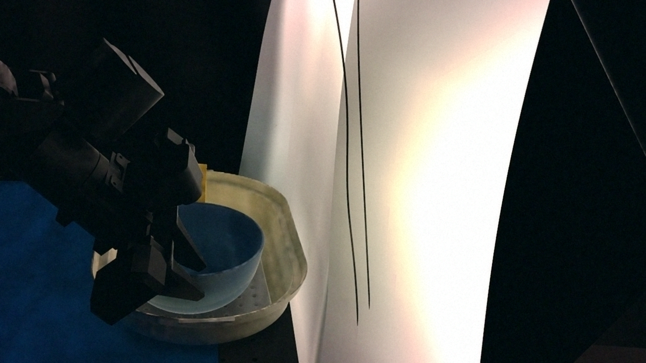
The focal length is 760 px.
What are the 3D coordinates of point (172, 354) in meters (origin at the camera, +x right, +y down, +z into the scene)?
(-0.143, 0.164, 0.721)

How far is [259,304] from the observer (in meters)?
0.794

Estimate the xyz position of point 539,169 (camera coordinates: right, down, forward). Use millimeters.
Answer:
(275, -15, 967)

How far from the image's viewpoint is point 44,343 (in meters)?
0.718

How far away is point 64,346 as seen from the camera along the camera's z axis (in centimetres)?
71.6

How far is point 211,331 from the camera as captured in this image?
71.1 centimetres

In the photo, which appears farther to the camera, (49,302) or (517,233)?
(517,233)

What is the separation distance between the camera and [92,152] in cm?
61.9

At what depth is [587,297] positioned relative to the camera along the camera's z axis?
2.743 feet

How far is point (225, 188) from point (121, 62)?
15.07 inches

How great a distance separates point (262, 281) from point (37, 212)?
12.25 inches

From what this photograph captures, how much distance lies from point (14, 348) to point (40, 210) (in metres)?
0.270

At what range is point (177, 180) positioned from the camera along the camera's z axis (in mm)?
614

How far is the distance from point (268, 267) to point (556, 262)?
0.342 metres

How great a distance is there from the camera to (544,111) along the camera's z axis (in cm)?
93.2

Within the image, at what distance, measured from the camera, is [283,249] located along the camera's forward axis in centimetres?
84.0

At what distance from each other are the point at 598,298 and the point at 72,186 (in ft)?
1.832

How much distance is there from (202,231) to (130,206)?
220 mm

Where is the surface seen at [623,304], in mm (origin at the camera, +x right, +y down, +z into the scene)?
(315, 129, 798)

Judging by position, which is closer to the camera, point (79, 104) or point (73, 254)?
point (79, 104)

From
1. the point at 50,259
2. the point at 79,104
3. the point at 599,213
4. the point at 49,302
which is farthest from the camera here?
the point at 599,213

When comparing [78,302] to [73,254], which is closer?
[78,302]

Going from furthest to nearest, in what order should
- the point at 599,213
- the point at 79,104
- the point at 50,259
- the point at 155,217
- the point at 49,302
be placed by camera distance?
the point at 599,213 → the point at 50,259 → the point at 49,302 → the point at 155,217 → the point at 79,104
